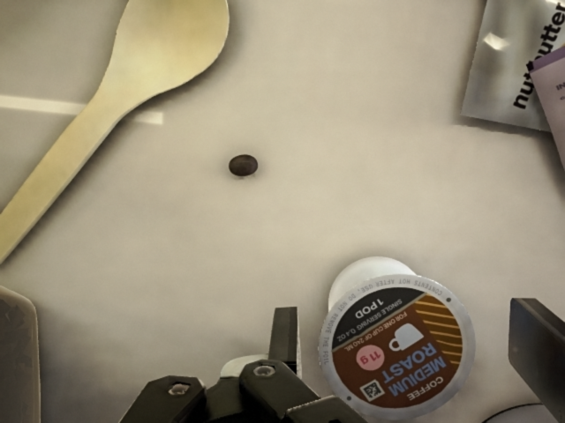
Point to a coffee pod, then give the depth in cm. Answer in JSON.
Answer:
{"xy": [372, 359], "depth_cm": 16.7}

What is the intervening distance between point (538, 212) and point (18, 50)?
209mm

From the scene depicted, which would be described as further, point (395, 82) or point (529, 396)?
point (529, 396)

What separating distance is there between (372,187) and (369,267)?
0.033m

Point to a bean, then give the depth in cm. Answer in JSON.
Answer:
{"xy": [243, 165], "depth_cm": 19.7}

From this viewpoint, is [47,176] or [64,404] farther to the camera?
[64,404]

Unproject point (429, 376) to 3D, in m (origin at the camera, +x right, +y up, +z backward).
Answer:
(0.048, -0.054, -0.168)

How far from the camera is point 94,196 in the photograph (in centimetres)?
20.6

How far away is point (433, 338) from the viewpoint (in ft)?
0.544

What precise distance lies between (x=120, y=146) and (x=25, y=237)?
5.5cm

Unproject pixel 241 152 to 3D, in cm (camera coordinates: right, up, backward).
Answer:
(-1.6, 2.3, -20.1)

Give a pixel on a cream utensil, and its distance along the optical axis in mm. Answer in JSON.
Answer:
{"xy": [162, 35], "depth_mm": 192}

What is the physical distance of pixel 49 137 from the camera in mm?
202

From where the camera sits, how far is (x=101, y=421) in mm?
224

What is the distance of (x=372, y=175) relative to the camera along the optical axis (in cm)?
20.2

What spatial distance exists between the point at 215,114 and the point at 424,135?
80 millimetres

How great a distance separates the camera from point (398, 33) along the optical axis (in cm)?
19.2

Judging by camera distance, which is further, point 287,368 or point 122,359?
point 122,359

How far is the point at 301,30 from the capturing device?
0.193m

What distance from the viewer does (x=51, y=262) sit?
0.211 m
